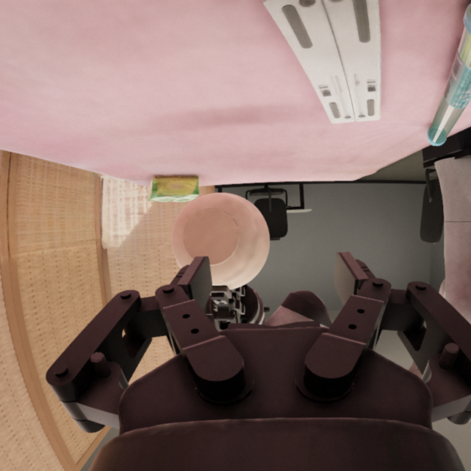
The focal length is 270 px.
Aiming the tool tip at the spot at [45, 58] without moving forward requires 16.7 cm to the left and 15.3 cm up.
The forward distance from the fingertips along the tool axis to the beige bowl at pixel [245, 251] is 10.4 cm.
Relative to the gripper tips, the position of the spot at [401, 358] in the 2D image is lower.
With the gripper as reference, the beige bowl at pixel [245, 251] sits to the left.
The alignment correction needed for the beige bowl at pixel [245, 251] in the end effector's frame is 2.5 cm to the left and 3.0 cm down.
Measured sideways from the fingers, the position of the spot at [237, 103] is 3.7 cm to the left.
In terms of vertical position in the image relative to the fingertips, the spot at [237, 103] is further up.
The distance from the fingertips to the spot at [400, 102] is 25.3 cm.
